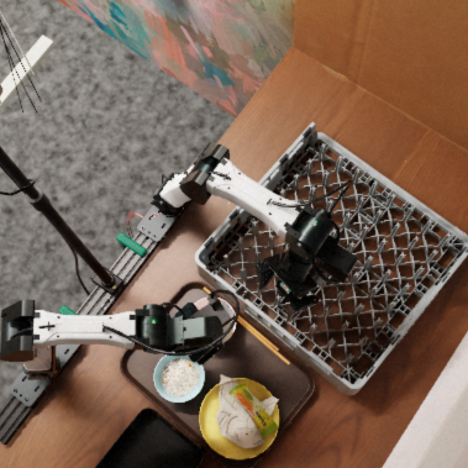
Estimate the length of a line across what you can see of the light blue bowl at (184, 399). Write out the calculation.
Actual span ≈ 11.8 cm
Opposite edges: (154, 379), (204, 379)
Apparent span = 204 − 154 = 50 px
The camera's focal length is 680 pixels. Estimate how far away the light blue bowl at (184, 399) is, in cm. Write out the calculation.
Distance = focal length × actual span / apparent span = 680 × 11.8 / 50 = 160.5 cm
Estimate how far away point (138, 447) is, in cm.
157.8
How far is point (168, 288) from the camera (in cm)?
168.6
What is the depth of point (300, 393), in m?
1.588
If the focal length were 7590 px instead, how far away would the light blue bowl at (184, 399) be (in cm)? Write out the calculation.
Distance = focal length × actual span / apparent span = 7590 × 11.8 / 50 = 1791.2 cm
